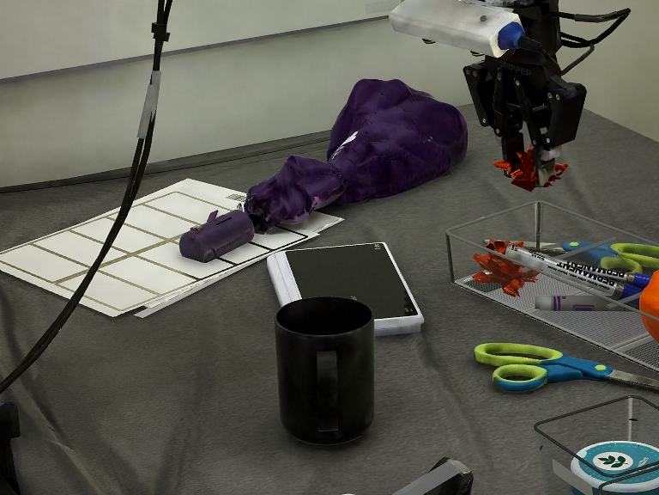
* **far object point (185,14) vs the black mug at (341,375):** Point (185,14)
* **closest to lens, the red ribbon bow at (522,170) or point (5,94):** The red ribbon bow at (522,170)
* **camera range to point (608,157):** 2.31 m
* **depth reading for point (182,173):** 2.30 m
* **point (107,113) distance from lens:** 2.30 m
* **depth at point (643,55):** 2.60 m
